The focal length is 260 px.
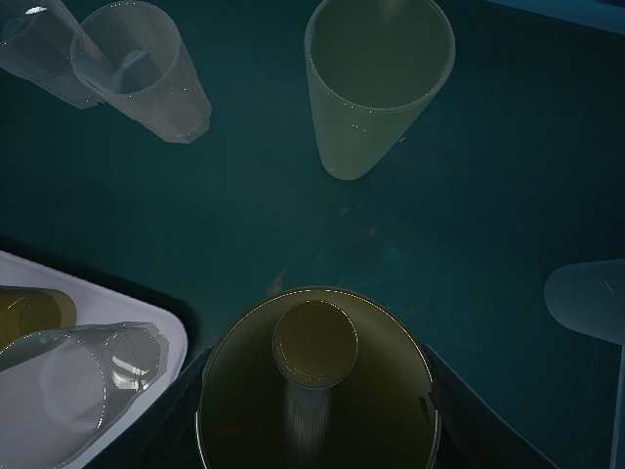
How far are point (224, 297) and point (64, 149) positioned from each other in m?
0.24

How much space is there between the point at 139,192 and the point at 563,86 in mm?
480

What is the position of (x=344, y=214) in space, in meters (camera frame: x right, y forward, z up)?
(0.033, 0.275, 0.021)

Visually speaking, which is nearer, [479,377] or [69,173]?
[479,377]

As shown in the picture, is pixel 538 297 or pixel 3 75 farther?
pixel 3 75

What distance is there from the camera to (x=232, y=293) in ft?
0.87

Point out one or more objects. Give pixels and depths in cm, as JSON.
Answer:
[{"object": "clear glass", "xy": [178, 107], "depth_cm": 22.9}, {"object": "tall green glass", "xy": [390, 60], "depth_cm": 19.4}]

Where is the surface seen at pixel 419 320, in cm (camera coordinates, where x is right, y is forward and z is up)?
(10.5, 26.0, -8.5)

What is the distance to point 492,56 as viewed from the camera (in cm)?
30.2

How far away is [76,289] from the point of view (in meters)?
0.26

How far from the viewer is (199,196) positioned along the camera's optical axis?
0.28 metres

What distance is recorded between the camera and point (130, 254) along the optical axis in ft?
0.88

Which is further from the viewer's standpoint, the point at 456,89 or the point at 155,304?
the point at 456,89

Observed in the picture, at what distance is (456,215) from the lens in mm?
275

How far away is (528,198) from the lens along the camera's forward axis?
0.911 feet

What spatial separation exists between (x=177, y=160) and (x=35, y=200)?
152mm

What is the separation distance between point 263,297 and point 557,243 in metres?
0.30

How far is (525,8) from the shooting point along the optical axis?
334 millimetres
